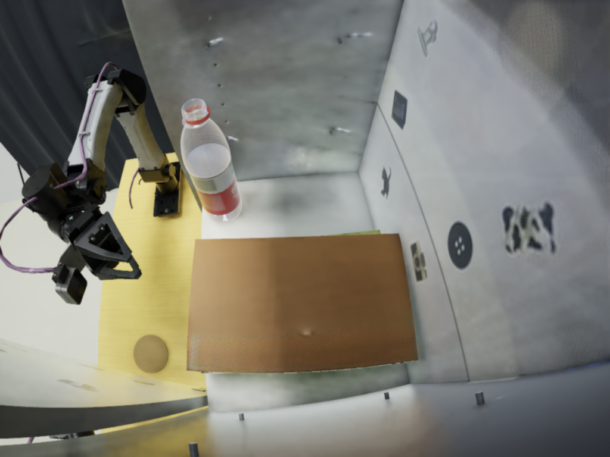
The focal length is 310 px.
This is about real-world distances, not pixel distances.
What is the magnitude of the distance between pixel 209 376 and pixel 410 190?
35.4cm

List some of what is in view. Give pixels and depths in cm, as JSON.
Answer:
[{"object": "brown book", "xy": [309, 327], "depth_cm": 33.3}, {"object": "brown round coaster", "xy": [156, 352], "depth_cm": 67.0}, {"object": "clear plastic water bottle", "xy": [215, 190], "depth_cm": 39.6}]

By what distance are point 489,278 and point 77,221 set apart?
47.7cm

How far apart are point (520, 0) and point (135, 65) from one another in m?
1.42

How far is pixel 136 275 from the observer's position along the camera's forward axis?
0.38 m

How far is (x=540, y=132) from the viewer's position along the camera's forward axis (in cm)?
14.0

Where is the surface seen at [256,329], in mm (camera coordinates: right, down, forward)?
(-55, 114, 329)

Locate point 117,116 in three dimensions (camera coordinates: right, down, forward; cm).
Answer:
(-42.3, -25.2, 57.0)

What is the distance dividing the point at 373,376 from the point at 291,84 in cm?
40.4

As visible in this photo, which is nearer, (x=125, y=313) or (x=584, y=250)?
(x=584, y=250)

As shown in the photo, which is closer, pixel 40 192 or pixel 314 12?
pixel 314 12

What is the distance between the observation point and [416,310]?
0.35m

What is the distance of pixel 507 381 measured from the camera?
171mm

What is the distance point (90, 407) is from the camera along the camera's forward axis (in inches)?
5.02

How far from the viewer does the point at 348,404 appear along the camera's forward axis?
29.4 cm

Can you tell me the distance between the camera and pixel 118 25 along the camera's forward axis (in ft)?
2.67

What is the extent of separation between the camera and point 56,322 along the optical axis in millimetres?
1343

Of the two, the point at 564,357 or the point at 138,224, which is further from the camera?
the point at 138,224
